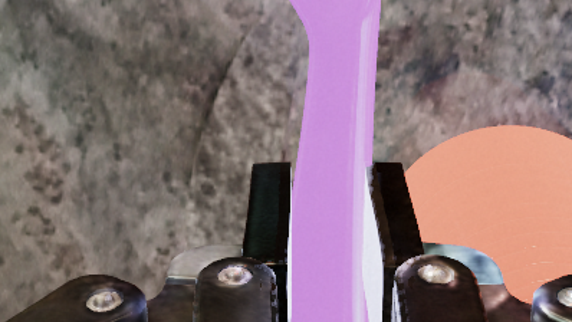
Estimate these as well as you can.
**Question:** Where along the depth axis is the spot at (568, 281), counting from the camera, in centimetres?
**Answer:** Somewhere near 14.2 centimetres.

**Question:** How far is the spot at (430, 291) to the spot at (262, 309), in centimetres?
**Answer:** Somewhere around 2.4 centimetres.

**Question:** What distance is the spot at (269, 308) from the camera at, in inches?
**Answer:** It's roughly 5.4 inches from the lens.

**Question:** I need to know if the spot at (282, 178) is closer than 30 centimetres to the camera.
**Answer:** yes

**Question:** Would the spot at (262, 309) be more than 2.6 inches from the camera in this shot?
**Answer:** yes

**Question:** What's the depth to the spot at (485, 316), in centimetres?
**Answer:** I'd estimate 13.5 centimetres.

